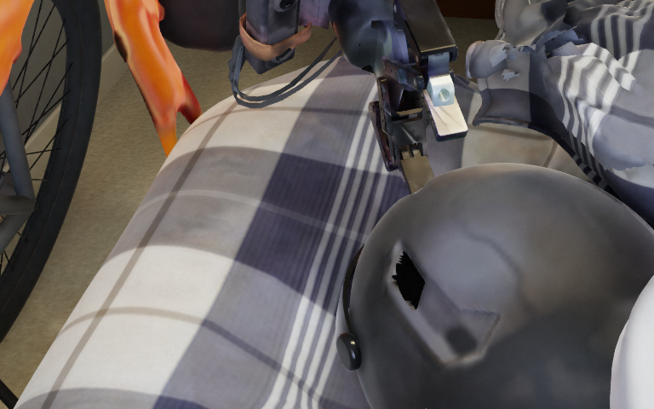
Question: am i right that the surface at column 516, row 222 is further from camera than the bike at column 88, row 53
Write 1 for yes and 0 for no.
Answer: 0

Question: Can you tell me whether the orange jacket at column 142, row 34 or the surface at column 423, row 12 is closer to the camera?
Answer: The surface at column 423, row 12

Question: Ranking the surface at column 499, row 393 and the surface at column 112, row 94 by distance from the camera, which comes out farther?
Answer: The surface at column 112, row 94

Question: Work out how far the surface at column 167, row 49 is from the camera's viewpoint.
Answer: Roughly 1224 mm

Question: Please report the distance between the lens and the surface at column 166, row 60.
Answer: Roughly 1210 mm

Question: How far does the surface at column 195, row 355 lie from the point of view of this shot?
Answer: Roughly 694 mm

Question: Measure the straight-line distance from the orange jacket at column 142, row 34 to the bike at column 88, row 53.
Answer: Roughly 501 mm

